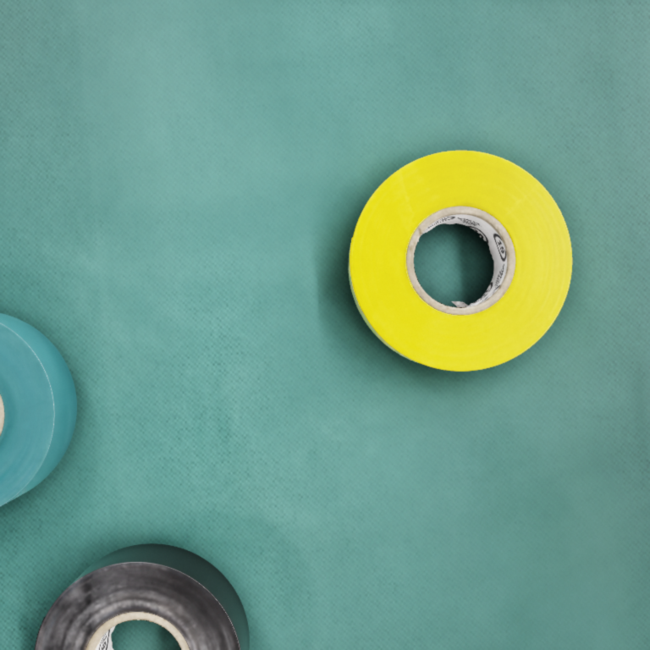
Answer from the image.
### Depth estimate for the spot at x=256, y=493, please.
I'd estimate 24.6 cm.

### Depth of the spot at x=389, y=405 from the viewer?
Roughly 24.6 cm from the viewpoint.

### How far off is the yellow tape @ x=399, y=203 from the black tape @ x=191, y=586?
Around 14.7 cm, point to point.

### Need depth of the black tape @ x=191, y=586 from the camera.
It's about 22.6 cm away.

